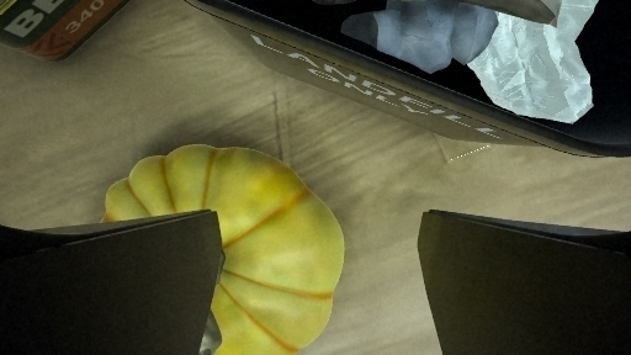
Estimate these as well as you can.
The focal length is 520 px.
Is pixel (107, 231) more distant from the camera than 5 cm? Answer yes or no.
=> yes
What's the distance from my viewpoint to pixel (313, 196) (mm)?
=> Estimated at 267 mm.
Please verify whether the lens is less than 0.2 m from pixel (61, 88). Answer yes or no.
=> no
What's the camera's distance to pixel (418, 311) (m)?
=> Roughly 0.31 m from the viewpoint.
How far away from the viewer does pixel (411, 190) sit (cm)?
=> 31 cm.
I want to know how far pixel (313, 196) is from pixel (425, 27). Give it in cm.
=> Close to 11 cm.
